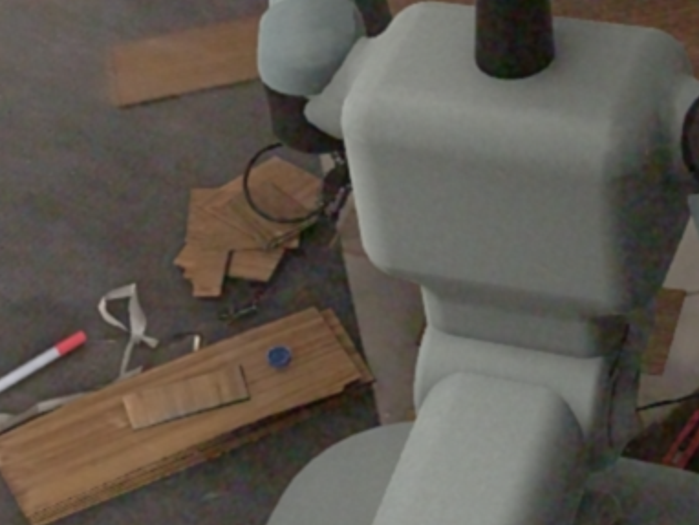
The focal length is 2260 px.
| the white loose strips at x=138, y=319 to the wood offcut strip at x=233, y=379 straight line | 0.7 ft |
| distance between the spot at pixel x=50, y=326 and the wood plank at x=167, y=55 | 1.9 ft |
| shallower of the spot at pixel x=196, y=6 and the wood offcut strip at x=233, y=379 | The wood offcut strip at x=233, y=379 |
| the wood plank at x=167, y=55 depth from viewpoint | 11.4 ft |
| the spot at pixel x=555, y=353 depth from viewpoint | 7.2 ft |
